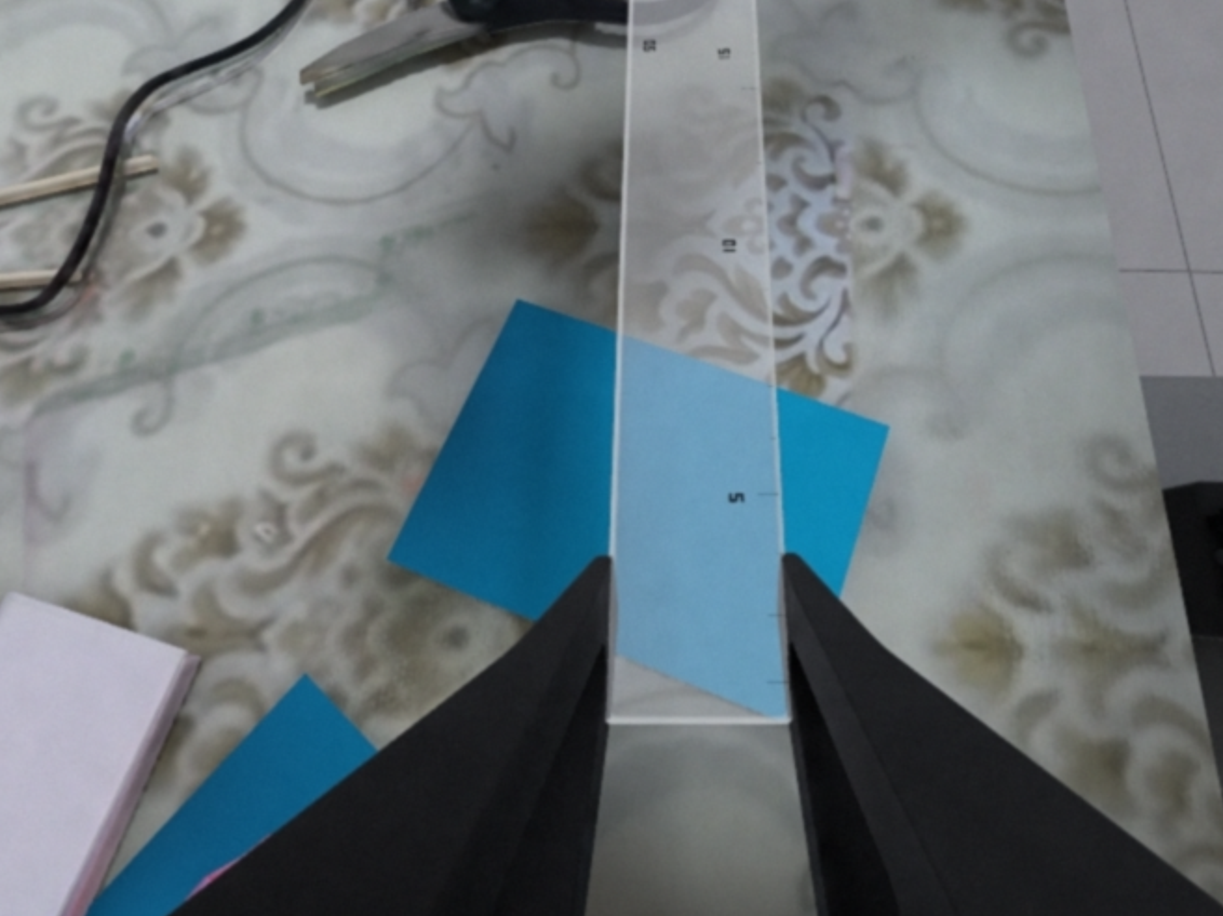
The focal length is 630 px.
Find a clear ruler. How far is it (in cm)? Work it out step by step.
Position in the image: (689, 460)
Edge pixels: (618, 307), (770, 307)
Span in pixels = 770 − 618 = 152 px
Real span ≈ 3.0 cm
Depth = focal length × real span / span in pixels = 630 × 3.0 / 152 = 12.4 cm
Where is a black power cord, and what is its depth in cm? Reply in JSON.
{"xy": [88, 224], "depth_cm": 25.4}
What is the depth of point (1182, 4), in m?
1.244
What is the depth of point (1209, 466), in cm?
75.4
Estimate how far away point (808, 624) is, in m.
0.084
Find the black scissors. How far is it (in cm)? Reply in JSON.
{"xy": [414, 32], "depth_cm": 28.1}
